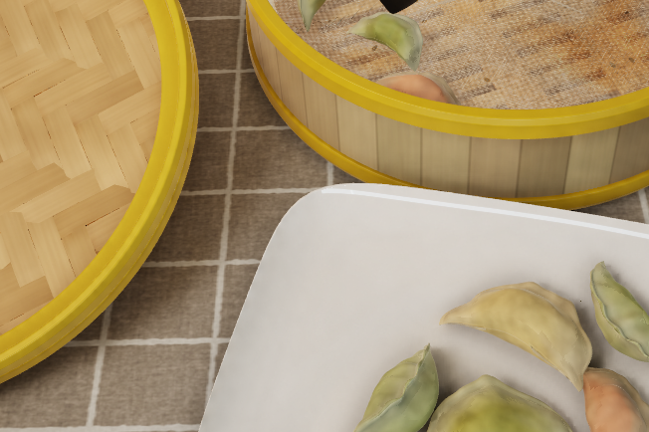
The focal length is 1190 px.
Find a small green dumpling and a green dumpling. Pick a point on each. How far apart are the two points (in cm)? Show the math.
Small green dumpling: at (389, 403), depth ≈ 45.1 cm
Green dumpling: at (609, 304), depth ≈ 48.2 cm
Offset across the image ≈ 9.6 cm
Depth offset = 48.2 - 45.1 = 3.1 cm
Straight-line distance = √(offset across the image² + depth offset²) = √(9.6² + 3.1²) = 10.1 cm
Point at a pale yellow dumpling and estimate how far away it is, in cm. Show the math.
Position in the image: (548, 336)
Edge pixels: (474, 297), (592, 353)
Size in pixels = √((592 - 474)² + (353 - 297)²) = 131 px
Real size ≈ 5.2 cm
Depth = focal length · real size / size in pixels = 1190 · 5.2 / 131 = 47.2 cm
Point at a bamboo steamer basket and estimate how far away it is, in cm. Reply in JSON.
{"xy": [457, 154], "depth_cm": 52.4}
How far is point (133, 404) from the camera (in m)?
0.497
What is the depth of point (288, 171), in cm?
57.6
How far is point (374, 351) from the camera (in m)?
0.499
